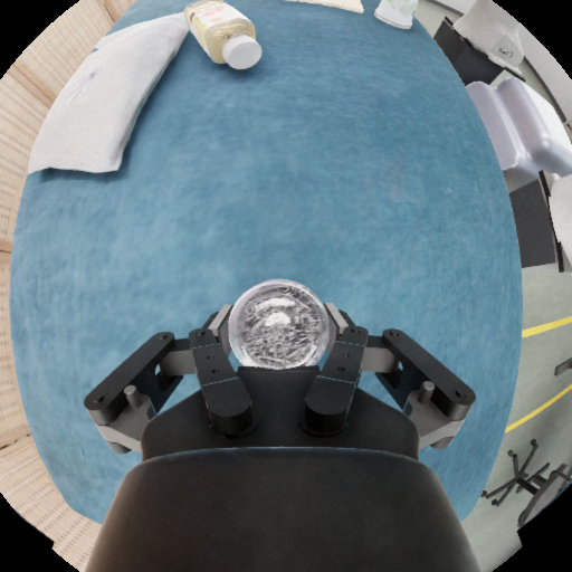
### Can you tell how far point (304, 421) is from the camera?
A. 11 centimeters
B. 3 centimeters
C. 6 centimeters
C

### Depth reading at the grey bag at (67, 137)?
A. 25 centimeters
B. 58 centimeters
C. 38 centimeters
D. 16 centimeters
D

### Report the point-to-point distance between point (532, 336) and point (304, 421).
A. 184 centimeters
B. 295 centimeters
A

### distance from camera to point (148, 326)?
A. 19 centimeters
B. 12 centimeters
A

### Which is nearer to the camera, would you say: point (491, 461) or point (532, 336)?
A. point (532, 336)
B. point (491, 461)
B

